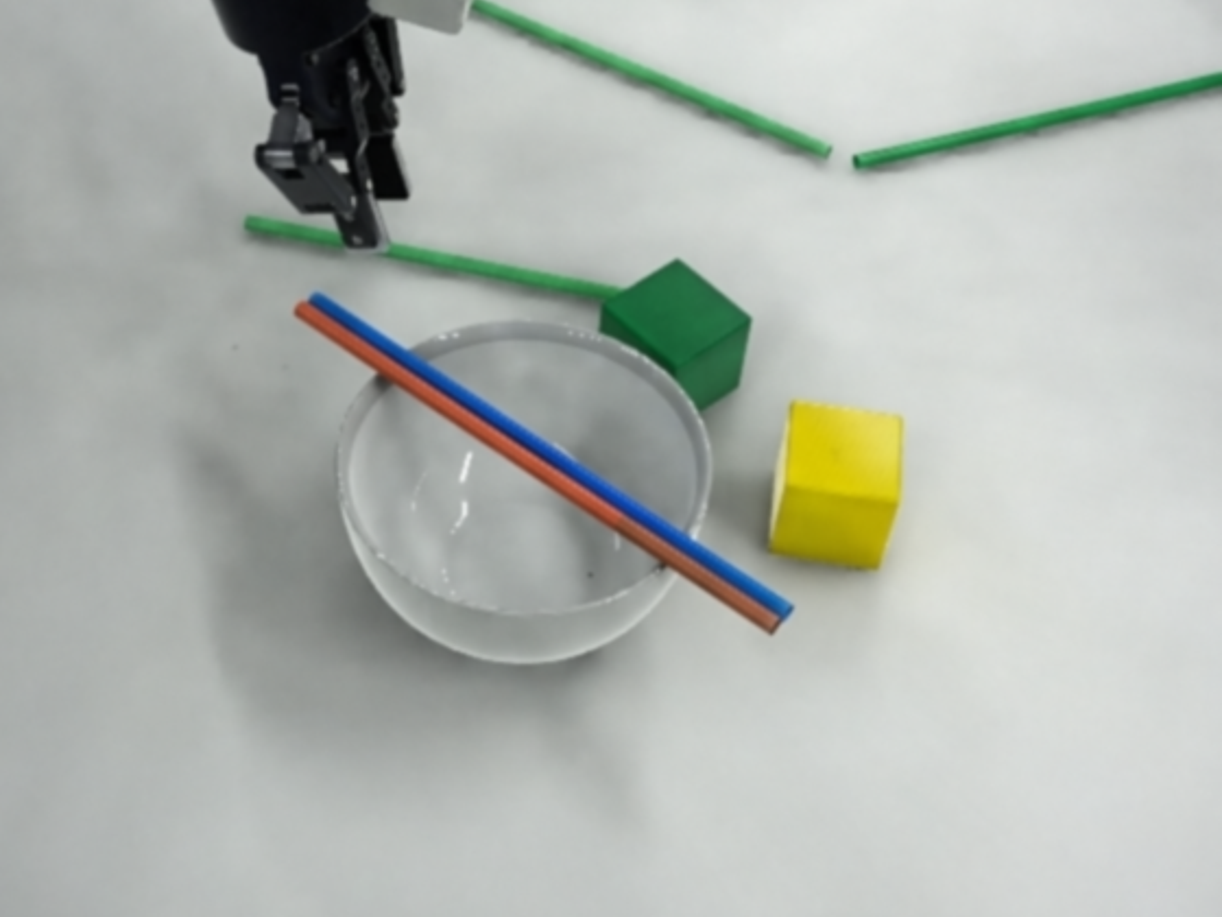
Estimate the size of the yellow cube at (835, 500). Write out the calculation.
True span ≈ 6.9 cm
Opposite edges: (826, 563), (849, 408)
Apparent span = √((849 - 826)² + (563 - 408)²) = 157 px
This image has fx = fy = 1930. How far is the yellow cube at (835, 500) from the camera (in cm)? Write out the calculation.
Depth = focal length × true span / apparent span = 1930 × 6.9 / 157 = 84.8 cm
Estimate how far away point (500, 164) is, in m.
1.009
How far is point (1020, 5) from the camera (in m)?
1.116
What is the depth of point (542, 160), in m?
1.013
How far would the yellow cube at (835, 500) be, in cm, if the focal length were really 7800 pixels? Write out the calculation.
Depth = focal length × true span / apparent span = 7800 × 6.9 / 157 = 342.8 cm
